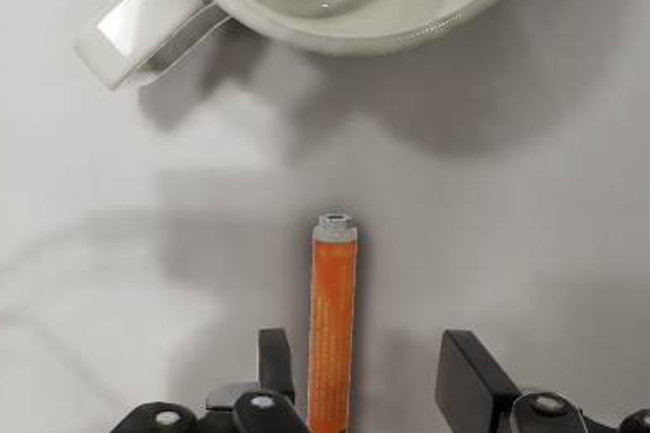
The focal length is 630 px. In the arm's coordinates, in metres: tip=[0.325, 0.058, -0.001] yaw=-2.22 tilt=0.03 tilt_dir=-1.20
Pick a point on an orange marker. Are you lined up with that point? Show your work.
Orange marker: pixel (325, 316)
Where the gripper would land: (327, 287)
Offset right in the picture: about 0.000 m
Offset up in the picture: about -0.011 m
Picture right, in the arm's axes = (cos(yaw), sin(yaw)) = (cos(-2.22), sin(-2.22)) = (-0.605, -0.797)
Picture up, in the arm's axes = (-sin(yaw), cos(yaw)) = (0.797, -0.605)
Move = offset right * picture right + offset up * picture up = 0.000 * (-0.605, -0.797) + (-0.011) * (0.797, -0.605) = (-0.009, 0.007) m
Target = tip + move = (0.325, 0.058) + (-0.009, 0.007) = (0.316, 0.065) m
Length of the move = sqrt((-0.009)^2 + 0.007^2) = 0.011 m
Lined up (within 0.02 m)? 0.011 < 0.02, so yes
